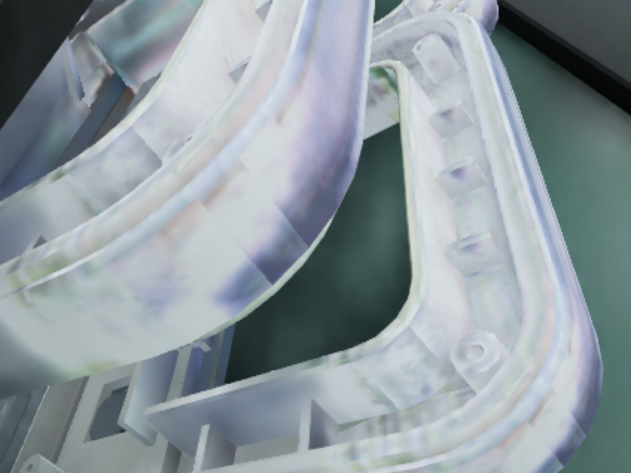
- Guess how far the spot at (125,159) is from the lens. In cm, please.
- 4.3 centimeters.
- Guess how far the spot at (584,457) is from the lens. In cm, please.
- 11.8 centimeters.
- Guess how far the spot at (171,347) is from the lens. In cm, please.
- 3.8 centimeters.
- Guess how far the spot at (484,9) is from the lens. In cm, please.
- 11.3 centimeters.
